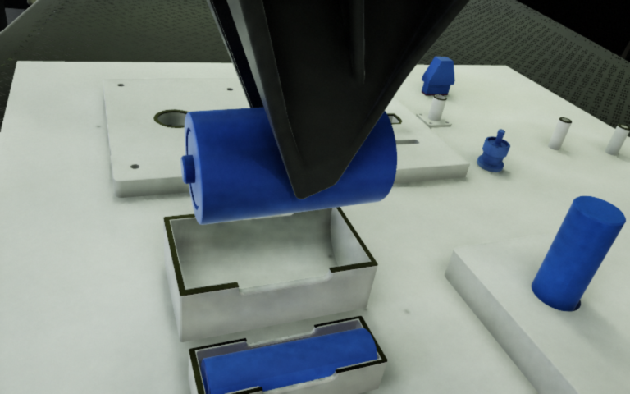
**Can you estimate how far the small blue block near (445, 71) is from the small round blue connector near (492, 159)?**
0.104 meters.

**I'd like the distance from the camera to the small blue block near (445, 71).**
0.362 meters.

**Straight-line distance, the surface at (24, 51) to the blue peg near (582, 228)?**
0.349 meters.

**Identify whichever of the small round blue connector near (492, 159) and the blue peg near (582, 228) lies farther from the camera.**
The small round blue connector.

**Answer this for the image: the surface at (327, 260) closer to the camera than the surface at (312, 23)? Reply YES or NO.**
NO.

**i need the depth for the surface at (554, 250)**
0.174 meters.

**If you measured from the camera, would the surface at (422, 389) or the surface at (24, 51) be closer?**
The surface at (422, 389).

